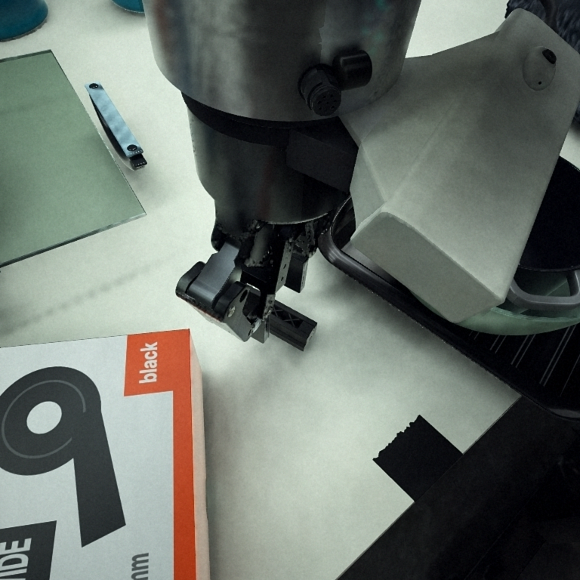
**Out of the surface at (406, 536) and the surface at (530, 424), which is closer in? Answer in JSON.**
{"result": "surface at (406, 536)"}

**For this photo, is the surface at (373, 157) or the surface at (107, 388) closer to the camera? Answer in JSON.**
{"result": "surface at (373, 157)"}

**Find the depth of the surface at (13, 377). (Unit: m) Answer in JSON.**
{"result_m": 0.225}

